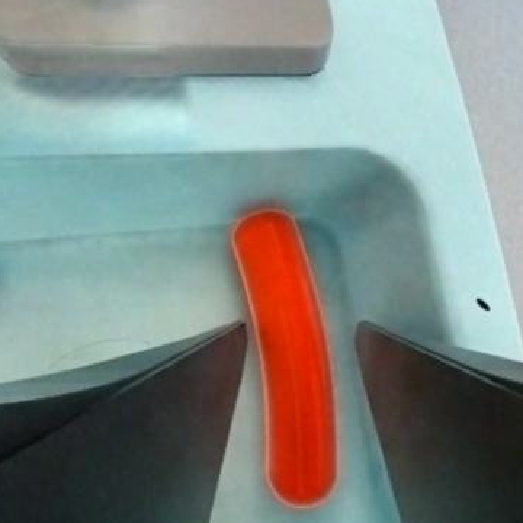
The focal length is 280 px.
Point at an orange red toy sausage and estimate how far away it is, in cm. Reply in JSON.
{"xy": [291, 474], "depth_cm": 9.3}
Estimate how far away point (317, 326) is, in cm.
10.2
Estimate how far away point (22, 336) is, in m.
0.106
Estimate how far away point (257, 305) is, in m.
0.102
